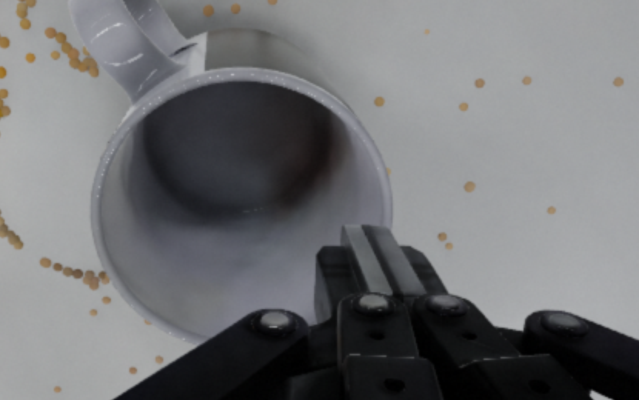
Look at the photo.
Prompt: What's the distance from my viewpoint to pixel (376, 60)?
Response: 28.9 cm

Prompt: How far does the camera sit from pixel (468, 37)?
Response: 29.1 cm

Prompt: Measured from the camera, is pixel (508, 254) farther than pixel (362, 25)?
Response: yes

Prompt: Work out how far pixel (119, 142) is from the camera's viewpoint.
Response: 18.4 cm

